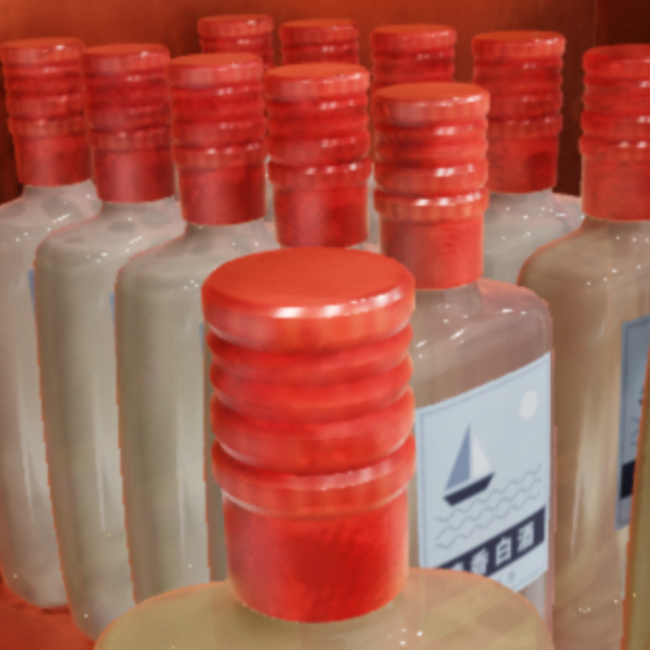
Camera distance of the point at (262, 387) in m? Just the number.
Answer:
0.125
How far into the scene is the point at (381, 150), counting from the camera in m? Just the number.
Answer:
0.240
Estimate the distance from the camera to the point at (626, 349). [m] Just the number.
Answer:
0.280
the depth at the point at (360, 578) in m? Just the number.
Answer:
0.133
